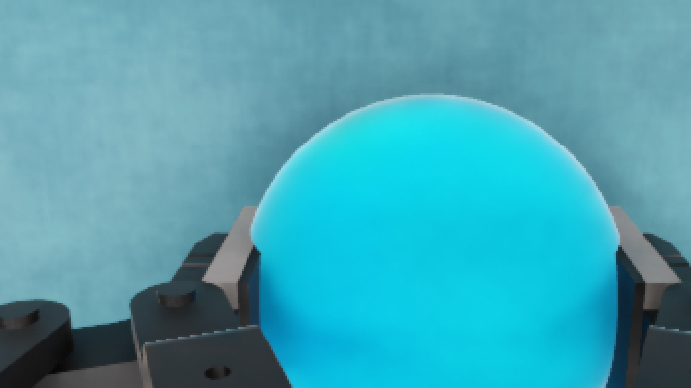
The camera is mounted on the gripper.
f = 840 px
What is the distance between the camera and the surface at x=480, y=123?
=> The distance between the lens and the surface at x=480, y=123 is 124 millimetres.
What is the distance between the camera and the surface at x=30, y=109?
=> The distance between the lens and the surface at x=30, y=109 is 166 millimetres.
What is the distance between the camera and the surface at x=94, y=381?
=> The distance between the lens and the surface at x=94, y=381 is 104 millimetres.
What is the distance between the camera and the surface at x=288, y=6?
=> The distance between the lens and the surface at x=288, y=6 is 157 millimetres.
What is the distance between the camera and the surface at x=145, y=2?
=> The distance between the lens and the surface at x=145, y=2 is 158 millimetres.
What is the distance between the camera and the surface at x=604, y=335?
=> The distance between the lens and the surface at x=604, y=335 is 120 millimetres.
